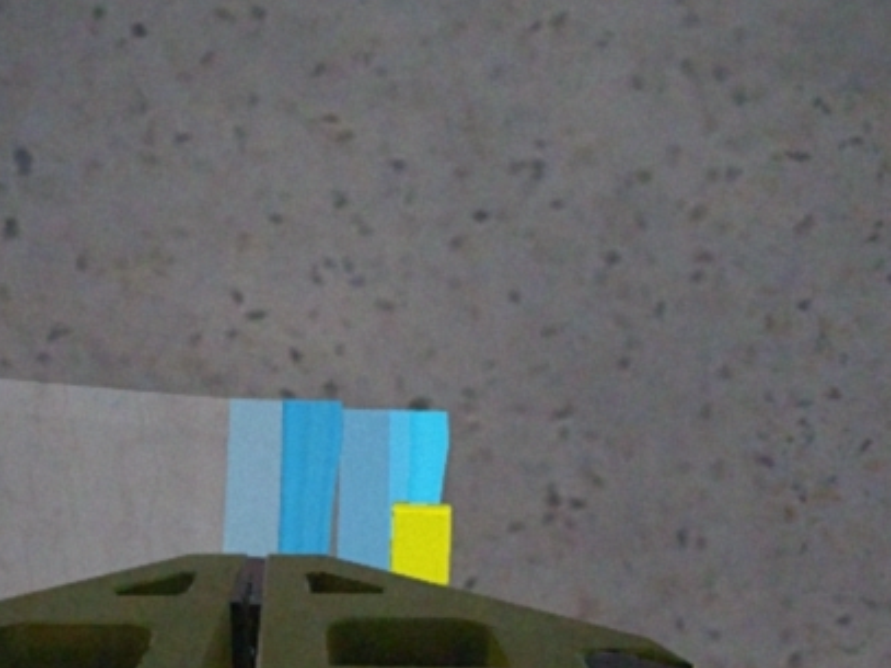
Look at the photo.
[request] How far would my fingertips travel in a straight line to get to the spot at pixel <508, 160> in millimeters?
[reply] 125 millimeters
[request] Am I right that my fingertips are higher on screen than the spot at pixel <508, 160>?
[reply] no
